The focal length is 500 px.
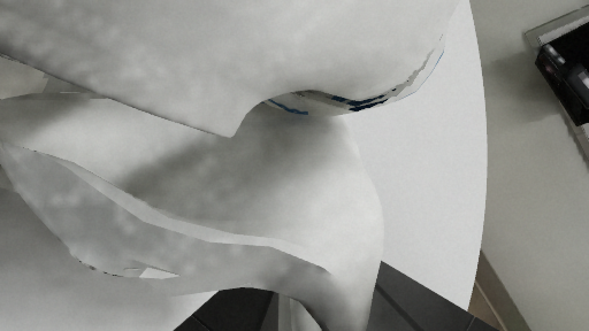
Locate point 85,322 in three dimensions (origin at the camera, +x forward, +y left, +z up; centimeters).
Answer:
(20.2, 8.5, -6.4)

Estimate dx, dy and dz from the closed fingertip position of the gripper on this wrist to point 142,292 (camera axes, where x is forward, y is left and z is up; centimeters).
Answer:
(11.3, 7.1, -3.2)

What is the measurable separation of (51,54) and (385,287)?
75 mm

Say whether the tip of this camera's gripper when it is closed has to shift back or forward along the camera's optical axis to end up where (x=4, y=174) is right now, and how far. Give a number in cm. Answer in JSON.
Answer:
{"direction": "forward", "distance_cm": 4.3}

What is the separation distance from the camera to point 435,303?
7.8cm

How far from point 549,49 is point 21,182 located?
1.318 m

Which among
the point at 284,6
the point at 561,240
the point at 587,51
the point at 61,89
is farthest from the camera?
the point at 561,240

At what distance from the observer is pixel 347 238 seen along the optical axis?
0.201 feet

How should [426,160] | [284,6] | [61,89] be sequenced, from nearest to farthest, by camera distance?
[284,6]
[61,89]
[426,160]

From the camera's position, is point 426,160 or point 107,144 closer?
point 107,144

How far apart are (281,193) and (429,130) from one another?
39.4cm

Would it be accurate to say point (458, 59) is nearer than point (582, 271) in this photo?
Yes

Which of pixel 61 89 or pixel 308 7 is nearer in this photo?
pixel 308 7

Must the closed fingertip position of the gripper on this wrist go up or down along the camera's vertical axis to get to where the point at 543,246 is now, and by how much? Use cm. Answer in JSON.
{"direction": "down", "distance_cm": 23.9}

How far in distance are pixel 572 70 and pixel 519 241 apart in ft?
2.244

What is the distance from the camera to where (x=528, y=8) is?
124.8 centimetres

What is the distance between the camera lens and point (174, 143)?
0.311 feet

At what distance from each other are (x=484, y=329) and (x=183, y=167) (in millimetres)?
54

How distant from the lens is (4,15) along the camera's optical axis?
1.9cm

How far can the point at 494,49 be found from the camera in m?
1.346

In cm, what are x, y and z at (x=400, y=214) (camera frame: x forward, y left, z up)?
(37.5, -8.0, -3.7)

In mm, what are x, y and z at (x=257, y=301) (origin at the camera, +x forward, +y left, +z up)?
(78, 6, -21)

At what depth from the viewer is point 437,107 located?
45.7 centimetres

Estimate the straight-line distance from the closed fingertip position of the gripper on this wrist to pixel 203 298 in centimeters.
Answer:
14.7

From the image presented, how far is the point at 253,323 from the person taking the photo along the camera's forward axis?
0.229 ft

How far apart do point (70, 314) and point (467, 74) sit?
0.448 meters

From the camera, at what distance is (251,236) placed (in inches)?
2.09
